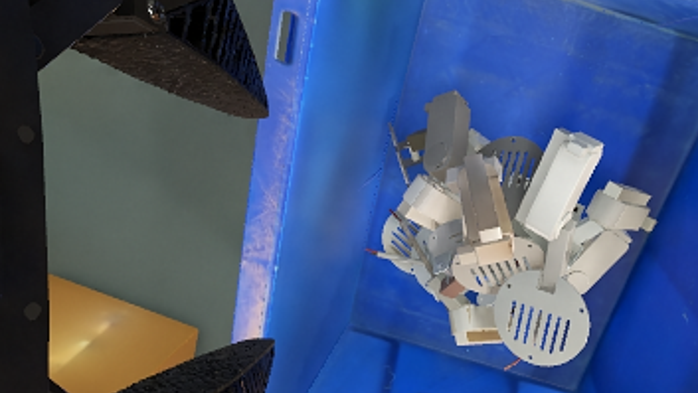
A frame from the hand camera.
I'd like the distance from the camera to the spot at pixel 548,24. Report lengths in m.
0.387 metres

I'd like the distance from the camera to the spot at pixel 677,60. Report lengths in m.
0.364 metres

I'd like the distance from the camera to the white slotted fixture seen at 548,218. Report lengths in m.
0.316 metres

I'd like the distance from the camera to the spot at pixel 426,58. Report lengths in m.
0.425 metres

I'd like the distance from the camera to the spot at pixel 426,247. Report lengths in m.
0.472 metres

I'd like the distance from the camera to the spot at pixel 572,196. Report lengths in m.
0.307 metres

